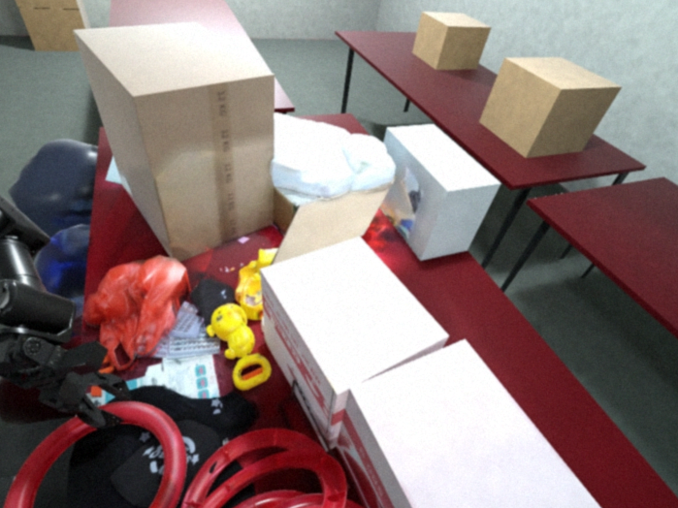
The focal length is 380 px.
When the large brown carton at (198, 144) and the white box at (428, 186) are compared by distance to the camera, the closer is the large brown carton.
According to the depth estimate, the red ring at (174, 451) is 76.1 cm from the camera.
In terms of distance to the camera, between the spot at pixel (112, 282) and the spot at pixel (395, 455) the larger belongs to the spot at pixel (112, 282).
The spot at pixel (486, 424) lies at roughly 63.5 cm from the camera.
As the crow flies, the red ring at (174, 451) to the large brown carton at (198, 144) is 71.3 cm.
